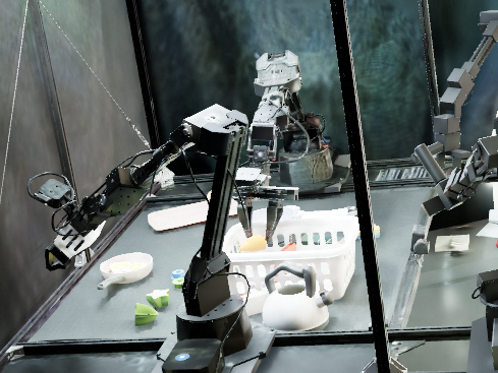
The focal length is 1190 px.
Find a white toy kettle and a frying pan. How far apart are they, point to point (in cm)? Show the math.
White toy kettle: at (282, 308), depth ~ 217.5 cm
Frying pan: at (132, 257), depth ~ 267.1 cm
Difference in the image plane ~ 29.8 cm
Depth difference = 267.1 - 217.5 = 49.6 cm
Distance = sqrt(difference in the image plane**2 + depth difference**2) = sqrt(29.8**2 + 49.6**2) = 57.9 cm
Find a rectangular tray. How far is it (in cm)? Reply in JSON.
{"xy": [178, 214], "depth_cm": 297.6}
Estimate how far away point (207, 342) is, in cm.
205.8
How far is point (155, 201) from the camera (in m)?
3.10
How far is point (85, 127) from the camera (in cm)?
279.9
